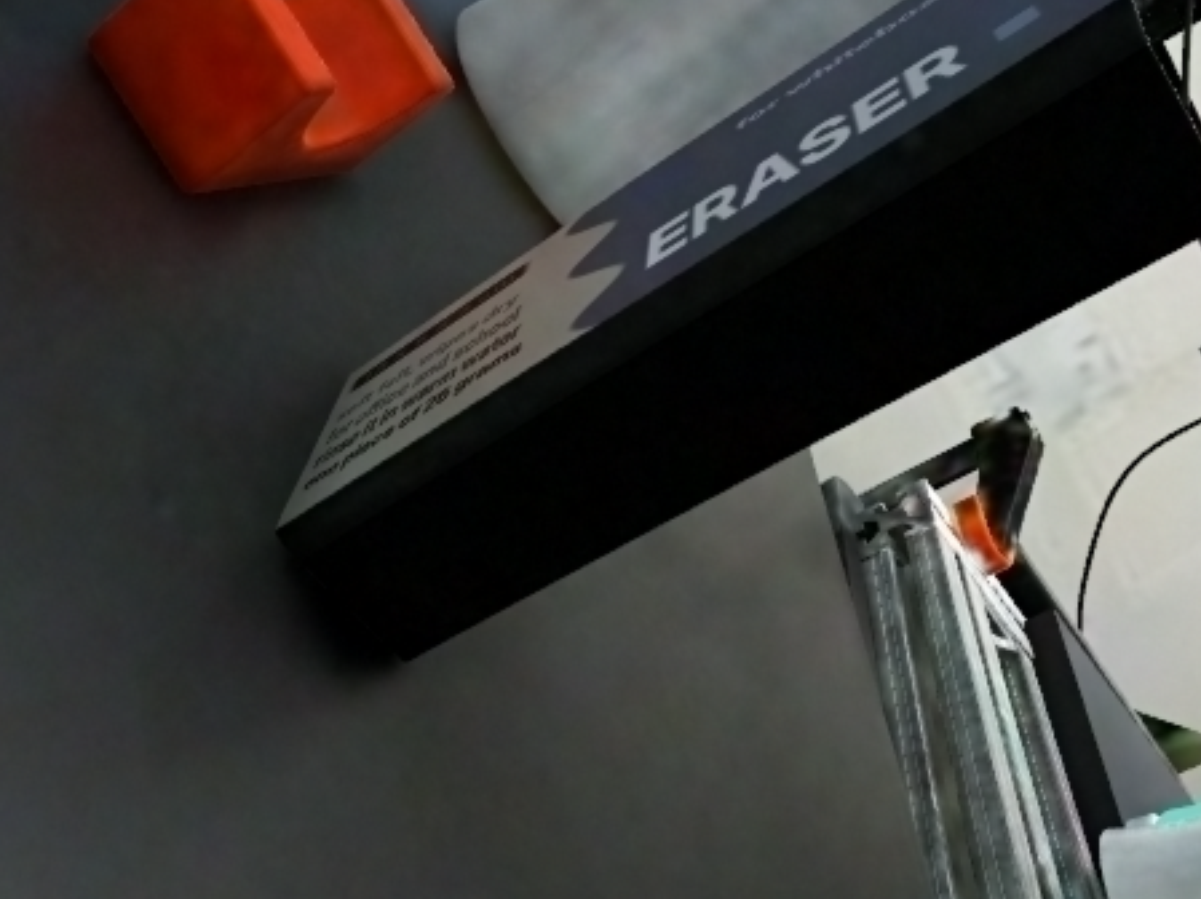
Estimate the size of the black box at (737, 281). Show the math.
Real size ≈ 12.5 cm
Edge pixels: (275, 533), (1155, 54)
Apparent size = √((1155 − 275)² + (533 − 54)²) = 1002 px
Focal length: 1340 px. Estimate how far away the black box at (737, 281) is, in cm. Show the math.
Depth = focal length × real size ÷ apparent size = 1340 × 12.5 ÷ 1002 = 16.7 cm
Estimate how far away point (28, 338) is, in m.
0.172
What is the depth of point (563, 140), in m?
0.346
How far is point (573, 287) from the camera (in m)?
0.186
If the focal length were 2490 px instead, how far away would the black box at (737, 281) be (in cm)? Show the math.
Depth = focal length × real size ÷ apparent size = 2490 × 12.5 ÷ 1002 = 31.1 cm
